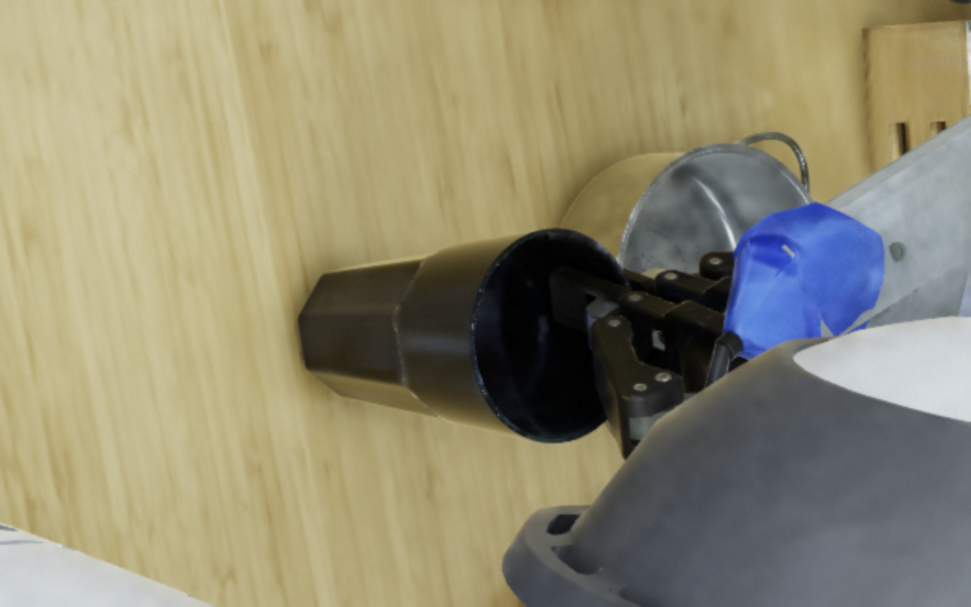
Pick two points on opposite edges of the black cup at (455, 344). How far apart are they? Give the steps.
Actual span ~ 6.7 cm
Opposite edges: (442, 418), (475, 240)
Span in the image = sqrt((475 - 442)**2 + (418 - 240)**2) = 181 px
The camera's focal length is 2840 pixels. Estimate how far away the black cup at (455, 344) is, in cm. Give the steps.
Distance from the camera = focal length * actual span / span in the image = 2840 * 6.7 / 181 = 105.1 cm
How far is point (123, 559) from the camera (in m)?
1.069
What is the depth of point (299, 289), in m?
1.112
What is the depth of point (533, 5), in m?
1.177
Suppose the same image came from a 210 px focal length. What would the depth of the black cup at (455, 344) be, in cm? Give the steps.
Distance from the camera = focal length * actual span / span in the image = 210 * 6.7 / 181 = 7.8 cm
